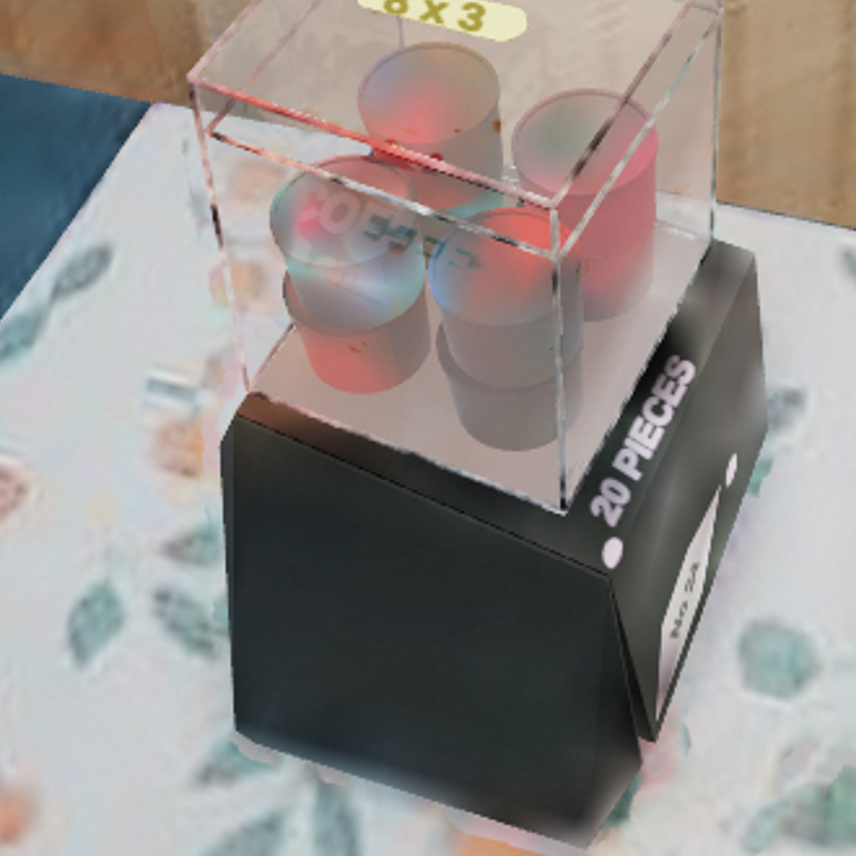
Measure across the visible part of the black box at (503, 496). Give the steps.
True size ~ 13.5 cm
Opposite edges: (236, 411), (718, 566)
Size in the image = sqrt((718 - 236)**2 + (566 - 411)**2) = 506 px
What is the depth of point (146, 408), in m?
0.580
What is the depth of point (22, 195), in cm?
63.9
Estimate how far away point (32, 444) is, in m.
0.574
